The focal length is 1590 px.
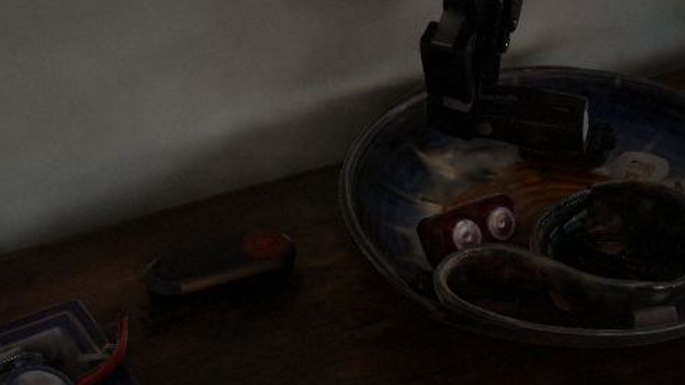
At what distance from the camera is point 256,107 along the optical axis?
3.415 feet

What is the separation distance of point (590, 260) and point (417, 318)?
110 millimetres

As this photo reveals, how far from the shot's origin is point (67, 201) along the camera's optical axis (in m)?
1.017

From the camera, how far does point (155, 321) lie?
0.950 metres

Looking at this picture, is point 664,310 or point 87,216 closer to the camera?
point 664,310

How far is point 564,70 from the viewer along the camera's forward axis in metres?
1.096

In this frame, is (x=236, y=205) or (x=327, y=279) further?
(x=236, y=205)

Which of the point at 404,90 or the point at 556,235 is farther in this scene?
the point at 404,90

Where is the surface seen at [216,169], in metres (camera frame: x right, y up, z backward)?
(-0.083, 0.015, -1.054)

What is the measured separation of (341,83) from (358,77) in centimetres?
1.3

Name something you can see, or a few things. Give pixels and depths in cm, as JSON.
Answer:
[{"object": "white hook", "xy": [661, 168], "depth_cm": 104.9}, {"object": "black rounded block", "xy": [189, 273], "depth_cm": 95.6}]

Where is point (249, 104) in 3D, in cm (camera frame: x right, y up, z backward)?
(-6.1, 5.8, -103.7)

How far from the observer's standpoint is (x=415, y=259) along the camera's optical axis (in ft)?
3.212

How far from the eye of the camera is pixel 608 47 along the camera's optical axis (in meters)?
1.144

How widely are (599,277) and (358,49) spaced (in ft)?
0.812

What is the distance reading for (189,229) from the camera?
1034mm

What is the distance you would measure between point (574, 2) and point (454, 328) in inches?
11.17

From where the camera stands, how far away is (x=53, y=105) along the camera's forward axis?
97.6 centimetres
